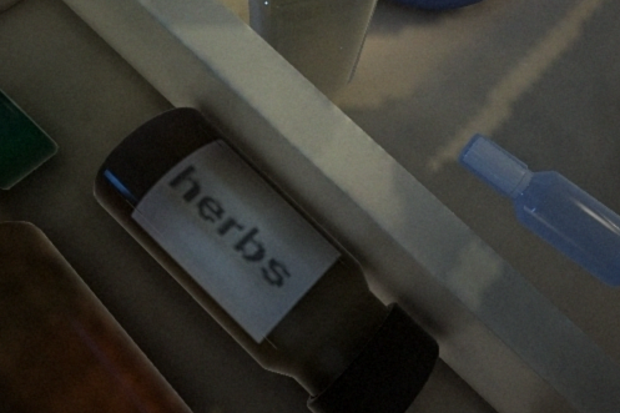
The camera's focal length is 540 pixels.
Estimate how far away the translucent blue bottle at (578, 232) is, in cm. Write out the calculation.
True span ≈ 2.3 cm
Opposite edges: (563, 253), (600, 202)
Apparent span = √((600 - 563)² + (253 - 202)²) = 63 px
Depth = focal length · true span / apparent span = 540 · 2.3 / 63 = 19.7 cm
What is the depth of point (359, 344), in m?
0.152
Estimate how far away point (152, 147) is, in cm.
15.6
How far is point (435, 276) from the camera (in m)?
0.128
